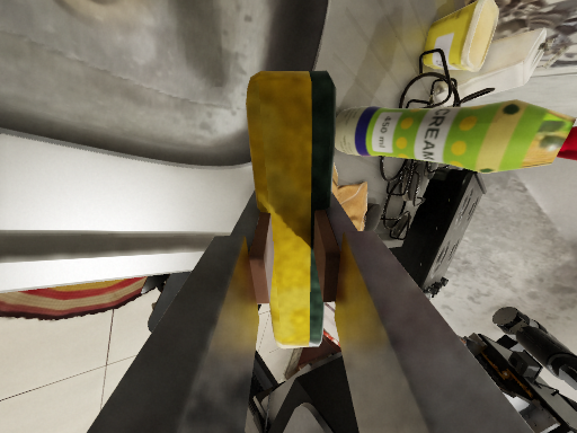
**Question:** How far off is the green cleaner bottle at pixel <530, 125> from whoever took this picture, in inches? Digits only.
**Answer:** 6.5

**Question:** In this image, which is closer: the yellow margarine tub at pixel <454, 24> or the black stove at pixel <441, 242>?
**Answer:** yellow margarine tub

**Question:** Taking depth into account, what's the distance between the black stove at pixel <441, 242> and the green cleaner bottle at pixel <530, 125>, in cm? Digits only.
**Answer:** 66.5

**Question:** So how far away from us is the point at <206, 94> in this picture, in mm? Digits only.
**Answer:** 295

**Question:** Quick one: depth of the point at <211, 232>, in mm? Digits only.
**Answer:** 236

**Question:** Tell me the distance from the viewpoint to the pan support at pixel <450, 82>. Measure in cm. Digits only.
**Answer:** 35.3

